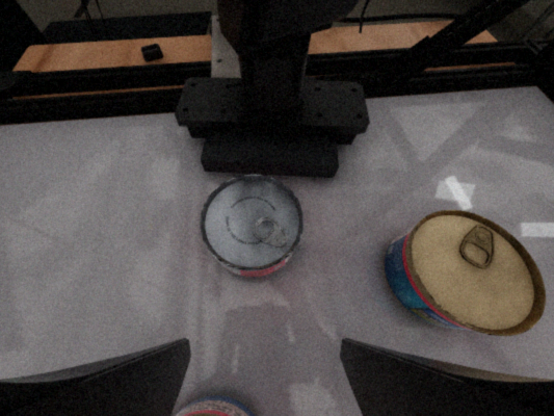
Do you think the can at (260, 271) or point (126, 231) is closer to the camera?
Answer: Should be the can at (260, 271).
Do you think point (347, 67) or point (37, 37) is closer to the camera?
Answer: Should be point (347, 67).
Do you think point (14, 29) or point (54, 61) is closer to the camera?
Answer: Should be point (54, 61).
Do you think point (48, 249) or point (415, 284) is closer to the camera?
Answer: Should be point (415, 284).
What is the direct line distance between the can at (260, 271) and point (126, 231)? No need to be exact.
Answer: Around 5 inches, point to point.
Estimate how far point (48, 249) lies from point (415, 284) in the physical scene. No need to be exact.
Answer: Straight line: 12 inches.
